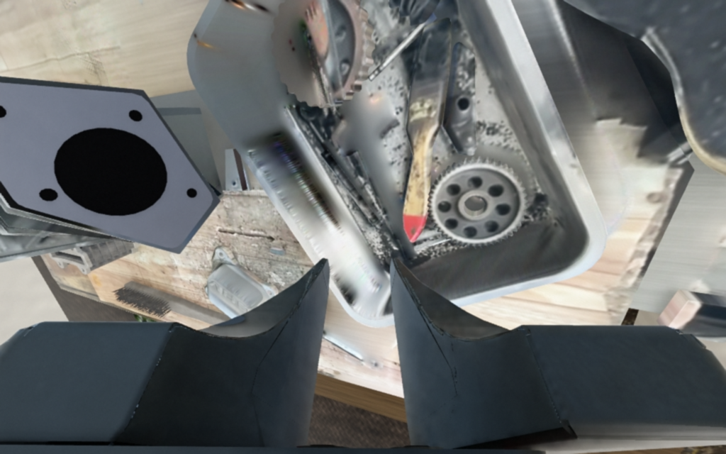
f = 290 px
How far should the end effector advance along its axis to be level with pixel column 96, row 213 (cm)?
3.7 cm
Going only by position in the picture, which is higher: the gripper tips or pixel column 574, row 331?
the gripper tips
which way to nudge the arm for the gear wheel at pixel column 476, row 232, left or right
right
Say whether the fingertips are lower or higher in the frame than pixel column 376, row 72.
lower
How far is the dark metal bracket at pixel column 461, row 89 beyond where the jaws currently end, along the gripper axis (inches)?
4.8 in
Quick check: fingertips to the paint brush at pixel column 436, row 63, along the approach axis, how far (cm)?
13.0 cm
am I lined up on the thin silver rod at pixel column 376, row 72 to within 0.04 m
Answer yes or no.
yes
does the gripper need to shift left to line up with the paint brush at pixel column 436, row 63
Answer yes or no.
no
